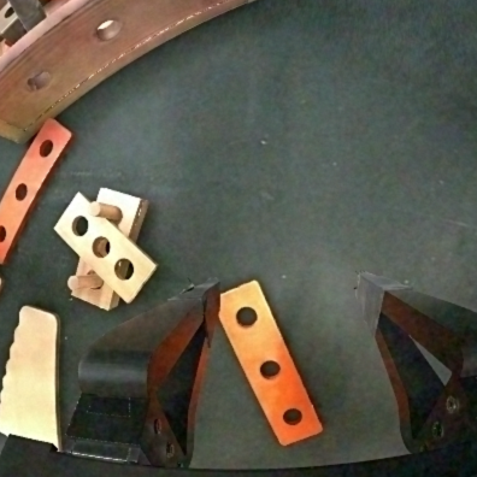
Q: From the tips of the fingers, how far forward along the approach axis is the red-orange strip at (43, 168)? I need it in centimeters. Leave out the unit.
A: 8.4
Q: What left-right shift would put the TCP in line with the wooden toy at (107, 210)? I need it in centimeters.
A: left 9.5
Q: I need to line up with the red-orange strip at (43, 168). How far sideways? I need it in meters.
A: left 0.161
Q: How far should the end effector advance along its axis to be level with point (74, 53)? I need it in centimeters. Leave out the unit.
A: 8.1
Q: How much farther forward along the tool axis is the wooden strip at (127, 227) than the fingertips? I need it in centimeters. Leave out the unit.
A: 5.0
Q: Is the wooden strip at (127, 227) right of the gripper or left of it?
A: left
